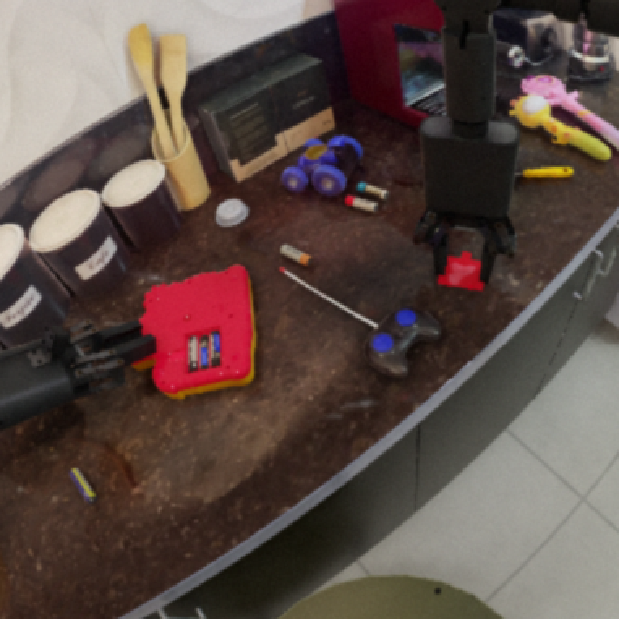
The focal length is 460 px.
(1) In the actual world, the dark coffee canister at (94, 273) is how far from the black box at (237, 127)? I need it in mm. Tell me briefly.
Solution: approx 323mm
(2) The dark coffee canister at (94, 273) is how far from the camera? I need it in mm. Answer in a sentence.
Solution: It's roughly 636mm from the lens.
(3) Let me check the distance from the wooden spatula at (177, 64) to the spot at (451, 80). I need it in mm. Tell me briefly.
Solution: About 467mm apart.
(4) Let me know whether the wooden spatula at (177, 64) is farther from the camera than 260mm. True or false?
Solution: True.
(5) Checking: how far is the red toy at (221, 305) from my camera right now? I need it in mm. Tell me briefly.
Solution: Maybe 568mm.
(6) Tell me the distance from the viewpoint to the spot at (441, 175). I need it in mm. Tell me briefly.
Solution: 427mm from the camera.
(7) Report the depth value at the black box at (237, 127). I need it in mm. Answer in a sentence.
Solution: It's roughly 698mm from the lens.
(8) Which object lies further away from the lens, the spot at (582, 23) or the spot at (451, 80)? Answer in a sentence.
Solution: The spot at (582, 23) is more distant.
